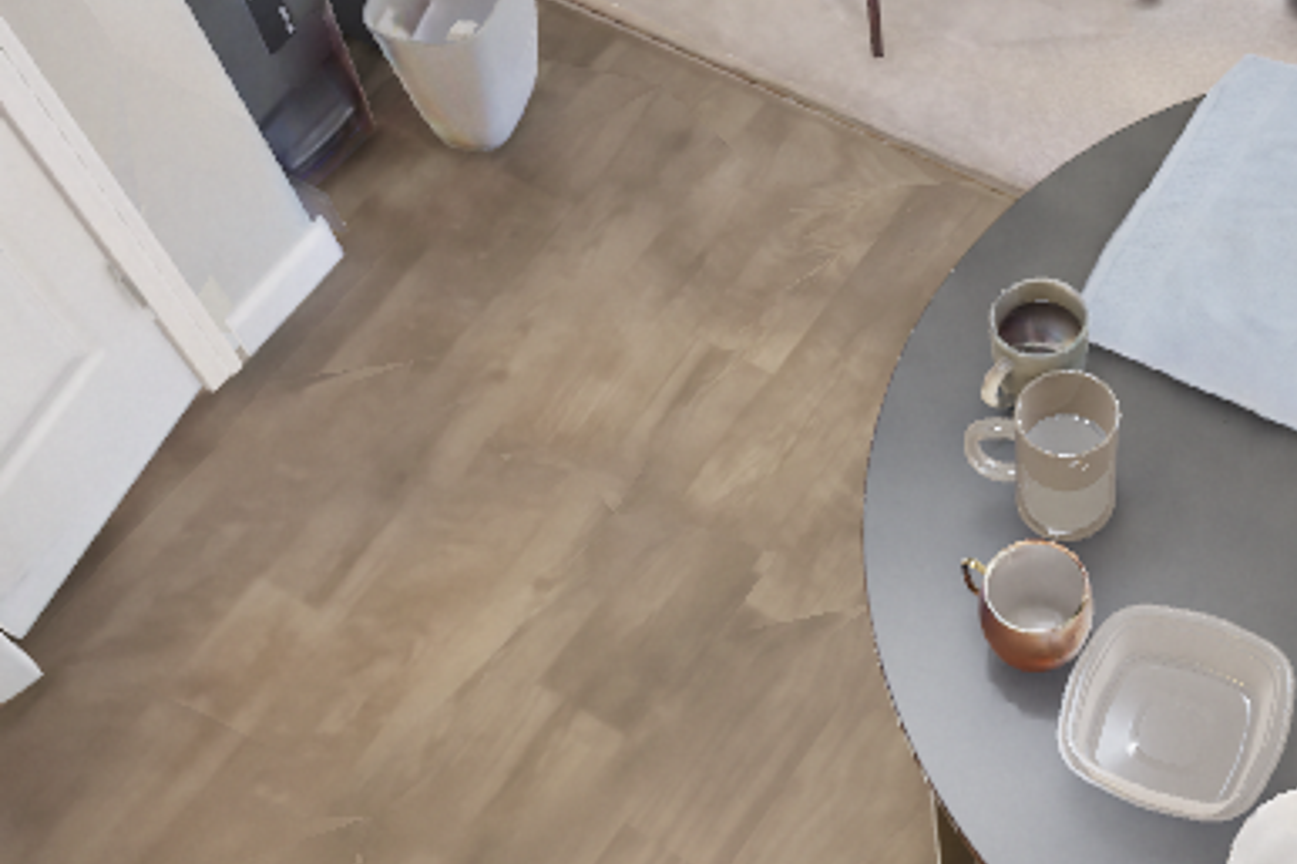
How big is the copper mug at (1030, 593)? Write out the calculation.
Real size: about 11.0 cm
Opposite edges: (1014, 545), (1056, 668)
Size in pixels = sqrt((1056 - 1014)^2 + (668 - 545)^2) = 130 px
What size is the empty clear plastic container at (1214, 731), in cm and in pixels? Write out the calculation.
Real size: about 17.8 cm
Opposite edges: (1079, 661), (1276, 760)
Size in pixels = sqrt((1276 - 1079)^2 + (760 - 661)^2) = 220 px
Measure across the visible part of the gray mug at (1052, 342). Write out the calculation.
Real size: about 8.6 cm
Opposite edges: (992, 342), (1087, 342)
Size in pixels = 1087 - 992 = 95 px
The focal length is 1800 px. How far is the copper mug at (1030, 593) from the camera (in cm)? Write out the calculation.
Distance from the camera = focal length * real size / size in pixels = 1800 * 11.0 / 130 = 152.3 cm
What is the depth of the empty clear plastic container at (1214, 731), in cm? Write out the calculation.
Distance from the camera = focal length * real size / size in pixels = 1800 * 17.8 / 220 = 145.6 cm
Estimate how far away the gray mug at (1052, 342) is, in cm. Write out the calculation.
Distance from the camera = focal length * real size / size in pixels = 1800 * 8.6 / 95 = 162.9 cm
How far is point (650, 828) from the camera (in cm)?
232.6
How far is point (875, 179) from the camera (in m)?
2.833
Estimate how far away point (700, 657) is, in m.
2.443
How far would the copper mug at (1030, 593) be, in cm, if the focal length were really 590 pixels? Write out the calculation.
Distance from the camera = focal length * real size / size in pixels = 590 * 11.0 / 130 = 49.9 cm
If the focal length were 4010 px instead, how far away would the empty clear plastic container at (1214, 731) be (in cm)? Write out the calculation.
Distance from the camera = focal length * real size / size in pixels = 4010 * 17.8 / 220 = 324.4 cm
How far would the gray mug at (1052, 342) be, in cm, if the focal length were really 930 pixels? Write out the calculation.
Distance from the camera = focal length * real size / size in pixels = 930 * 8.6 / 95 = 84.2 cm
